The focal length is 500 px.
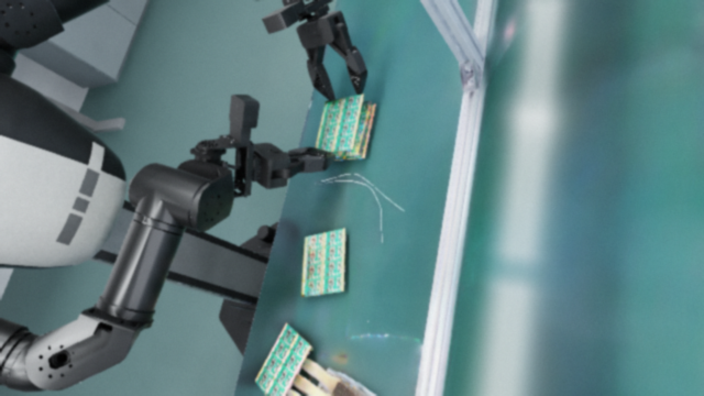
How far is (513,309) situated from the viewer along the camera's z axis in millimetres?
742

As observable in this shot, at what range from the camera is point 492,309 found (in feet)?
2.49

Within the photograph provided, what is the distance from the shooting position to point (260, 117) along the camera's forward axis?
2485mm

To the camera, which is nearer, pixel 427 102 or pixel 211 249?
pixel 427 102

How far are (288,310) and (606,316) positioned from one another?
0.56 m

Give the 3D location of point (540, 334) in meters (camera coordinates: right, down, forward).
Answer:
(0.267, 0.194, 0.708)

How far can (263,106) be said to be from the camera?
8.211 ft

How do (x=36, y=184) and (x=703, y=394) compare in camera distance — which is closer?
(x=703, y=394)

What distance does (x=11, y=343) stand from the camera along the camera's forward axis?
687 mm

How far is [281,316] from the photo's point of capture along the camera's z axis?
0.98 m

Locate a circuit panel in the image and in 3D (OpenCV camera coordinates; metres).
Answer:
[338, 116], at (-0.028, -0.166, 1.014)

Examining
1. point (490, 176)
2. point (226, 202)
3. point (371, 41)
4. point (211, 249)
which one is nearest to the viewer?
point (226, 202)

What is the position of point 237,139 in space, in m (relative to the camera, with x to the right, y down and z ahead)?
(-0.189, -0.097, 0.826)

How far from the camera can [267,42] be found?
2.69 m

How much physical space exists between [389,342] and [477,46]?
0.54m

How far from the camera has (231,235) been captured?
2.28m

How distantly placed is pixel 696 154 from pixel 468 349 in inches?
16.47

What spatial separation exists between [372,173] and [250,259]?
0.63 meters
